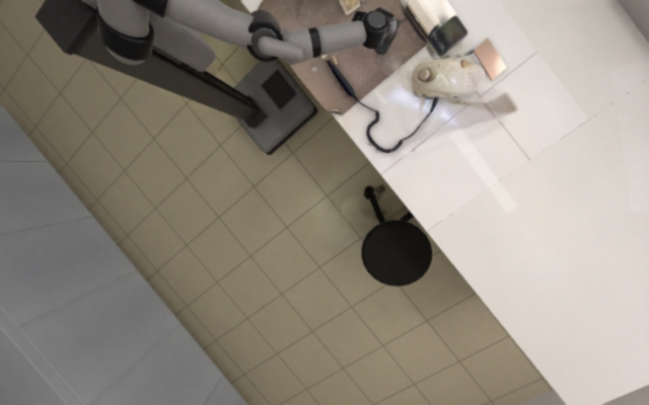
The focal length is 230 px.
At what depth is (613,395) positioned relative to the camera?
900mm

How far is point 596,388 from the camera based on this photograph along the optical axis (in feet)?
2.969

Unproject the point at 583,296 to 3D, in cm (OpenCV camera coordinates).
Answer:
(97.2, 35.2, 85.9)

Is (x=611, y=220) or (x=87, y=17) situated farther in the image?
(x=611, y=220)

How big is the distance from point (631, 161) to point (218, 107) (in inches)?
64.62

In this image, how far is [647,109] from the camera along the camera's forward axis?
0.742 m

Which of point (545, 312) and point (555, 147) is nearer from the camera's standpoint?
point (555, 147)

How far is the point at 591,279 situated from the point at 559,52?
2.678 feet

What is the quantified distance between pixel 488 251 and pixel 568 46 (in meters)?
0.732

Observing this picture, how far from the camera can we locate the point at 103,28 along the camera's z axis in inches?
18.86

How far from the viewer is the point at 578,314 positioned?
87.1 cm

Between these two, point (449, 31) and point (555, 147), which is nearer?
point (449, 31)

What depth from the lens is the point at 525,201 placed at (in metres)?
0.837

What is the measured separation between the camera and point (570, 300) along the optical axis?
86.8 cm

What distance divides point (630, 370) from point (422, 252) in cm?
82.4

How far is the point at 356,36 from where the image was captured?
57.9cm

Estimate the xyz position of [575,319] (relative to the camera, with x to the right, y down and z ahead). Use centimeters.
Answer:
(96.1, 44.8, 87.6)
